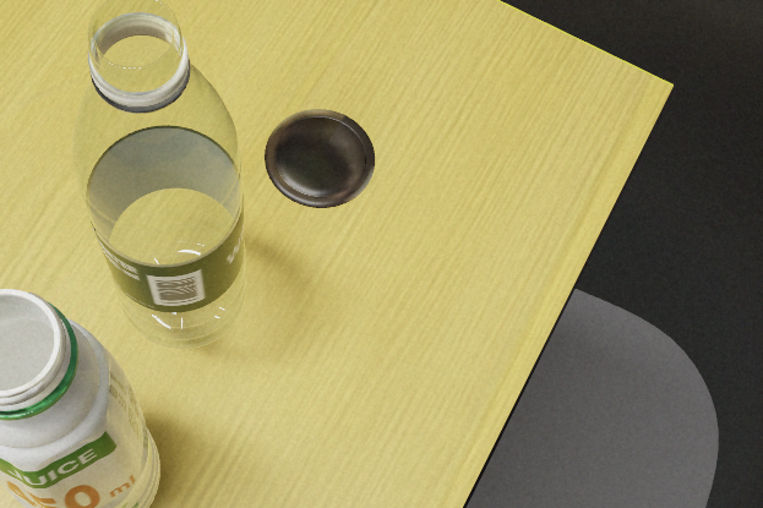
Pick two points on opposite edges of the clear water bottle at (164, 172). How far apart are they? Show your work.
Actual size ≈ 6.0 cm
Edge pixels: (77, 184), (242, 162)
Size in pixels = √((242 − 77)² + (184 − 162)²) = 166 px
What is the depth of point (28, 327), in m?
0.354
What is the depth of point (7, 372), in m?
0.390
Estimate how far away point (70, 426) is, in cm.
32.6
